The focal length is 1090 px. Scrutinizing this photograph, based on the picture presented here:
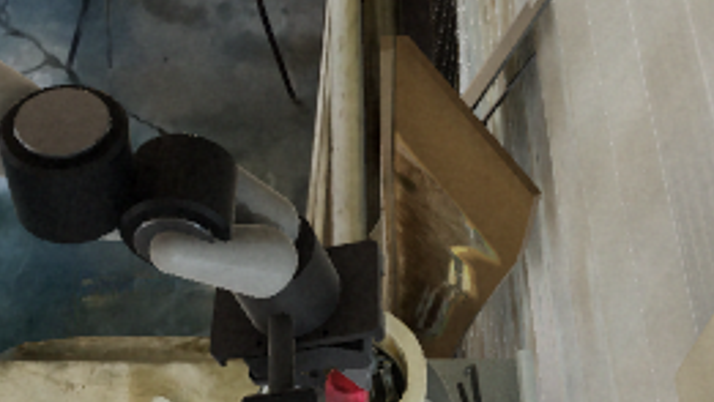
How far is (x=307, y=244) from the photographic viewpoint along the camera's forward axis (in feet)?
1.95

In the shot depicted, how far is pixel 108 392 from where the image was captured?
91.3 cm

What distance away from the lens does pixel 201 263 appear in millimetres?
545

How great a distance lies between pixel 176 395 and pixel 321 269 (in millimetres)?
363

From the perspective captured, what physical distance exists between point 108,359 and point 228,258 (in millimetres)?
452

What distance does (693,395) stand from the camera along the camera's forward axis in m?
0.47

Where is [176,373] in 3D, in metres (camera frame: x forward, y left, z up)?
(0.923, 0.154, -0.147)

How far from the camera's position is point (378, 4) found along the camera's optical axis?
179.7 centimetres

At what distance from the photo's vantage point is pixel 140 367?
3.035 feet

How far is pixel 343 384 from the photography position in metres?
0.69

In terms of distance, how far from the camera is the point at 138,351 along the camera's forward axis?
96.7 centimetres

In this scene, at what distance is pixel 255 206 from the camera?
0.58 meters

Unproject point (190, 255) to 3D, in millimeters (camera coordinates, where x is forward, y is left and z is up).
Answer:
(540, 84, -27)

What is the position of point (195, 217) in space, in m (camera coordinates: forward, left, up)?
(0.539, 0.081, -0.008)
